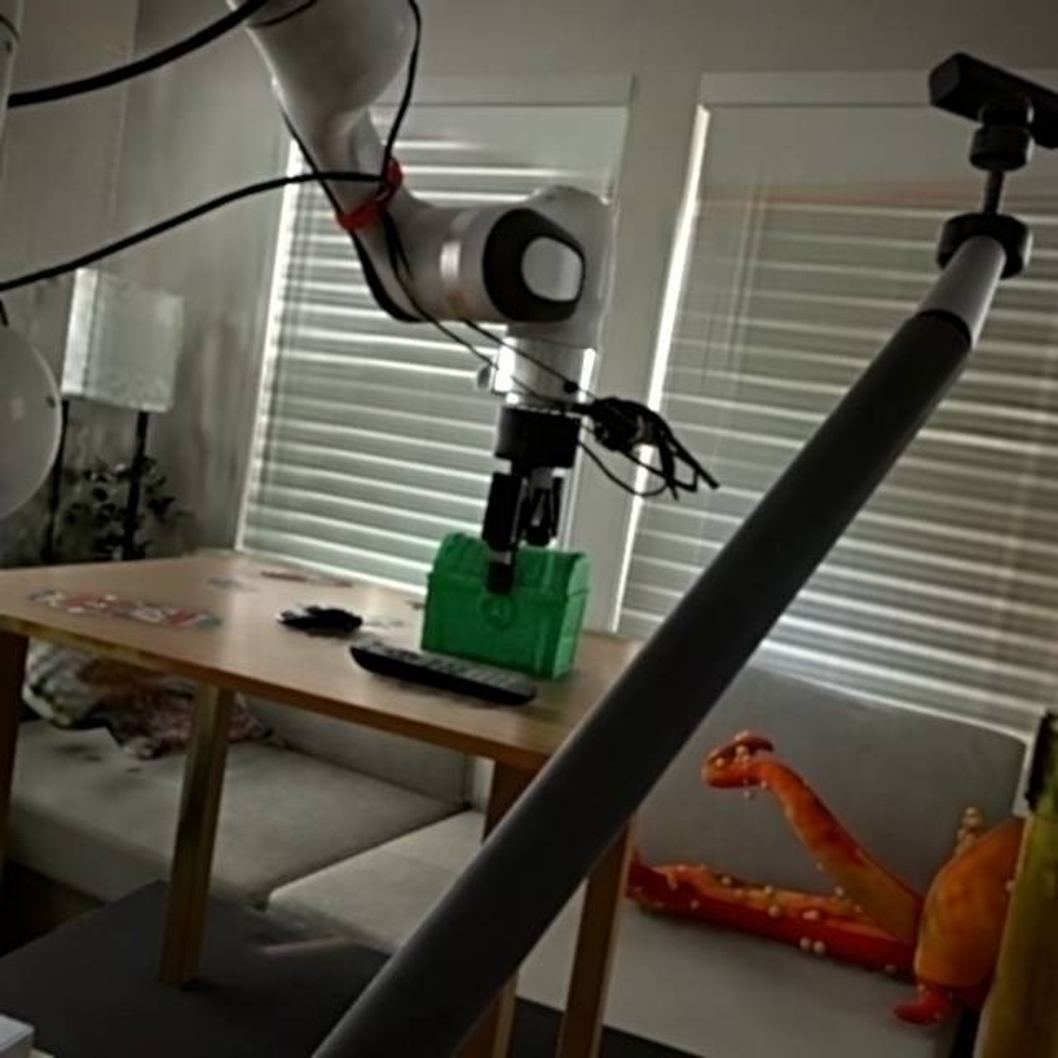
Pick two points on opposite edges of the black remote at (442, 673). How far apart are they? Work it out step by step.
Actual span ≈ 15.3 cm
Endpoints: (349, 650), (536, 697)
Span in pixels = sqrt((536 - 349)^2 + (697 - 650)^2) = 193 px
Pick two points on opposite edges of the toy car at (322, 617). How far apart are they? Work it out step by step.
Actual span ≈ 7.6 cm
Endpoints: (277, 616), (361, 619)
Span in pixels = sqrt((361 - 277)^2 + (619 - 616)^2) = 84 px
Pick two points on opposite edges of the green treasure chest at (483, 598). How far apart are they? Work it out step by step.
Actual span ≈ 14.6 cm
Endpoints: (426, 586), (583, 619)
Span in pixels = sqrt((583 - 426)^2 + (619 - 586)^2) = 160 px
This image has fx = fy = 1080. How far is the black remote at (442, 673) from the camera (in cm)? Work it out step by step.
Distance from the camera = focal length * actual span / span in pixels = 1080 * 15.3 / 193 = 85.6 cm
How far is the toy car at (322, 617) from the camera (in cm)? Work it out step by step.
Distance from the camera = focal length * actual span / span in pixels = 1080 * 7.6 / 84 = 97.7 cm
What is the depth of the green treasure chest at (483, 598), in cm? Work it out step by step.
Distance from the camera = focal length * actual span / span in pixels = 1080 * 14.6 / 160 = 98.5 cm
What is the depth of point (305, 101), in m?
0.745
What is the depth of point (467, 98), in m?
2.446
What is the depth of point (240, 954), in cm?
141.7
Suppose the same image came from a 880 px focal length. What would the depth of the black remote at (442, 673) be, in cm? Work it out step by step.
Distance from the camera = focal length * actual span / span in pixels = 880 * 15.3 / 193 = 69.8 cm
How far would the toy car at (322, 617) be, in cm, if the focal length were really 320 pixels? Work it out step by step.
Distance from the camera = focal length * actual span / span in pixels = 320 * 7.6 / 84 = 29.0 cm
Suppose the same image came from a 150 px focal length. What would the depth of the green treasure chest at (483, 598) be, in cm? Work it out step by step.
Distance from the camera = focal length * actual span / span in pixels = 150 * 14.6 / 160 = 13.7 cm
